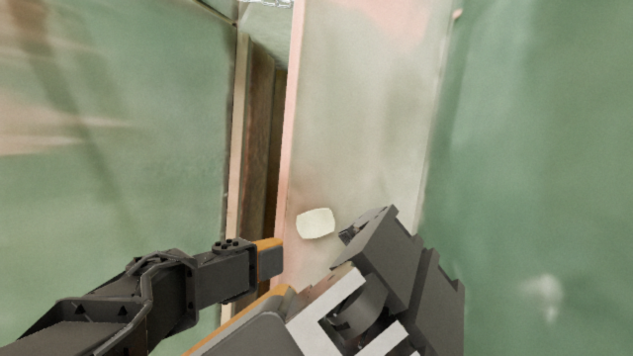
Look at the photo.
**Quick one: depth of the spot at pixel (562, 352)?**
11.2cm

**Estimate the real-world distance between the spot at pixel (32, 319) and the spot at pixel (130, 11).**
35.6cm

**The spot at pixel (32, 319) — depth?**
28.1cm

**Say which is nearer to the lens: the spot at pixel (355, 260) or the spot at pixel (130, 11).**
the spot at pixel (355, 260)

**am i right that the spot at pixel (628, 294) is further from camera than the spot at pixel (543, 333)
Reply YES or NO.**
NO

**What is the distance between the camera and the spot at pixel (627, 340)?**
9.2cm

**How far is the spot at pixel (562, 352) from the spot at pixel (543, 333)?**
0.9cm

